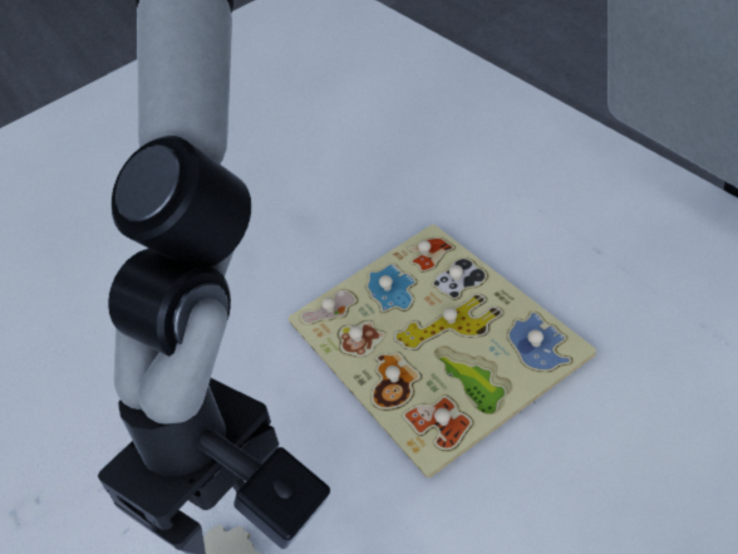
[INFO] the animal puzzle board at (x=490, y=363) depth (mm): 693
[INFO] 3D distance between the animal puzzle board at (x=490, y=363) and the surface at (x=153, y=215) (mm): 357
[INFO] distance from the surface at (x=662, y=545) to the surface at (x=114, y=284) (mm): 404
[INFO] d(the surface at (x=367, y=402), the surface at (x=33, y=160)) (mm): 657
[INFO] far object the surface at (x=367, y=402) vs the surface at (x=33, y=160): surface at (x=33, y=160)
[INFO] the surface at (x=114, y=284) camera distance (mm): 469
